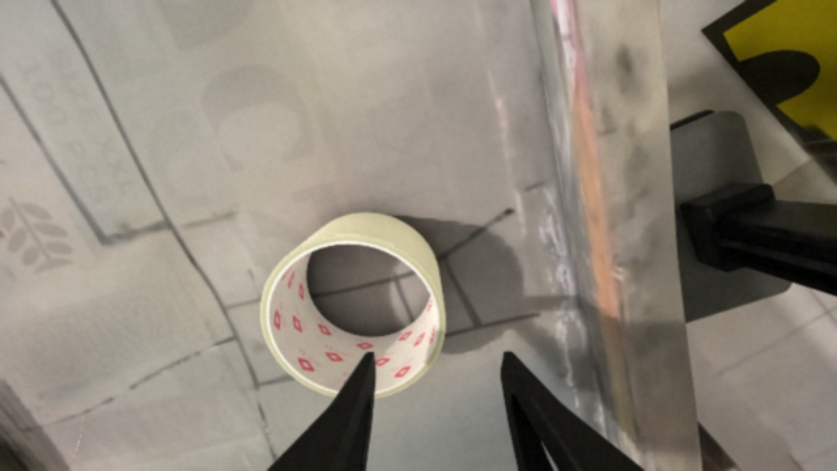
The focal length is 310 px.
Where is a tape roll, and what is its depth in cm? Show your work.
Pixel: (296, 329)
Edges: (285, 369), (433, 253)
Size in pixels = √((433 - 285)² + (369 - 253)²) = 188 px
True size ≈ 9.1 cm
Depth = focal length · true size / size in pixels = 310 · 9.1 / 188 = 15.0 cm
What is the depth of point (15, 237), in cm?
18.4
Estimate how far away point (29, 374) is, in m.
0.207
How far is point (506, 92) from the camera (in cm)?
16.2
